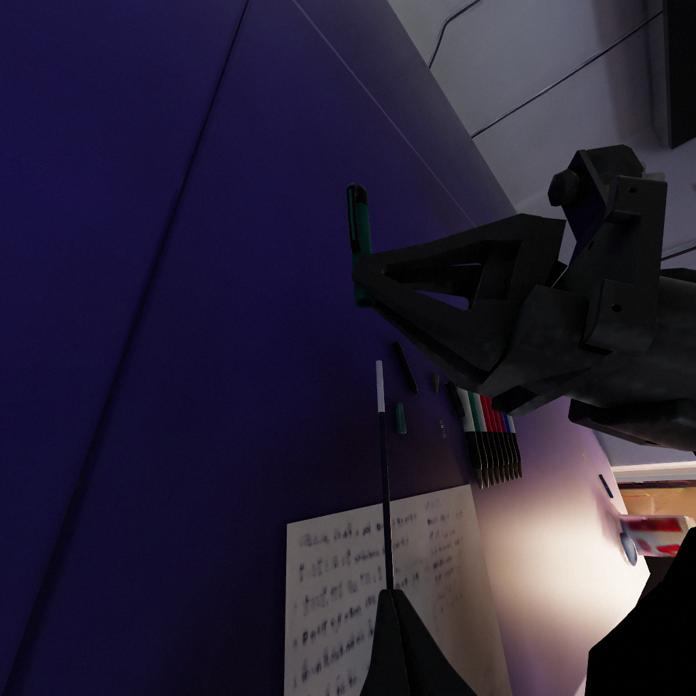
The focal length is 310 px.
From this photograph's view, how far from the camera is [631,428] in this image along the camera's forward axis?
4.55 inches

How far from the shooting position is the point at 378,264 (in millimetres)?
150

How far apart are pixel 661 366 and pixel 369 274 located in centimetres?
11.4

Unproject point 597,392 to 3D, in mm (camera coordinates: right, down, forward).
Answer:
(95, 17, 117)

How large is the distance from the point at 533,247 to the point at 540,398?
63 mm

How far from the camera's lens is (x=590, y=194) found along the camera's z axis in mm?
151

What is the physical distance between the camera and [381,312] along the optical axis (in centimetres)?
15.7

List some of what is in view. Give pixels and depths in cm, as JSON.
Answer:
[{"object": "thin dark ink refill", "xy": [383, 433], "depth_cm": 12.7}, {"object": "green pen barrel", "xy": [359, 222], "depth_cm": 16.8}]

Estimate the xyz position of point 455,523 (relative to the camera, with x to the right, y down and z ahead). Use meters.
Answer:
(0.093, 0.151, 0.264)

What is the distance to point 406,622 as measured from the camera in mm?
83

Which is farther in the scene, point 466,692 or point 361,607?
point 361,607

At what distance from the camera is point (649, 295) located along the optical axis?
8.3 centimetres

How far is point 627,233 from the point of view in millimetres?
99

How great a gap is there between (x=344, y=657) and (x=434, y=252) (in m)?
0.205

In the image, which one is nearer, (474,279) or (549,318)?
(549,318)

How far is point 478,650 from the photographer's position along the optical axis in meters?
0.231

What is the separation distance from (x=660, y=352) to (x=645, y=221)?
0.143ft

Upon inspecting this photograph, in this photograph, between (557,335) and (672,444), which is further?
(672,444)
